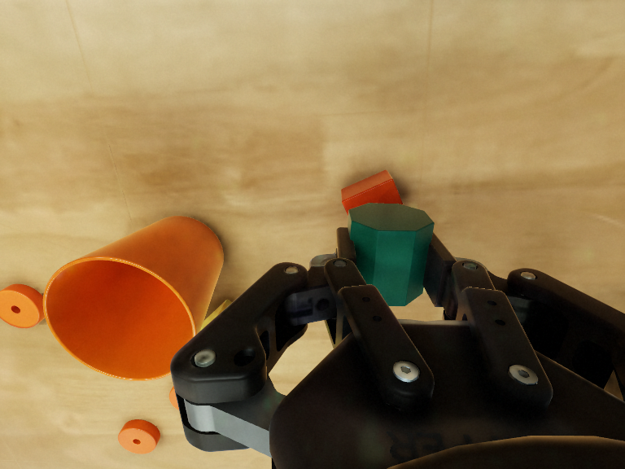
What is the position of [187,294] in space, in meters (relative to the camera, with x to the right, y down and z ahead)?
(-0.062, 0.030, 0.163)

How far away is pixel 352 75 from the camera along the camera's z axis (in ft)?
0.63

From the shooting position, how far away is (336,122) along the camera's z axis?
203 mm

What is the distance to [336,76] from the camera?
193mm

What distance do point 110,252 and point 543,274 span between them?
183 millimetres

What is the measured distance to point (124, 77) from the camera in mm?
198

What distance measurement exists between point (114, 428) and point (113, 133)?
287 mm

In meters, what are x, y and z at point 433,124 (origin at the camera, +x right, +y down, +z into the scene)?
(0.074, -0.067, 0.201)

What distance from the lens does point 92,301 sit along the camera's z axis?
0.630 feet

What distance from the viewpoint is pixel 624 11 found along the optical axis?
0.574ft

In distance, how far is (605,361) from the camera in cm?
10.4

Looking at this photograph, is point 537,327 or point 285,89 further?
point 285,89

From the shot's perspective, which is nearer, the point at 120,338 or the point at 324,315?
the point at 324,315

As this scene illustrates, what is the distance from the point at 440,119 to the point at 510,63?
1.81 inches

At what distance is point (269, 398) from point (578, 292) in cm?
10.4

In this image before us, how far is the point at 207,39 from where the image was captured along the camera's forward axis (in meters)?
0.19

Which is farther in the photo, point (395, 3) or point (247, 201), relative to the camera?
point (247, 201)
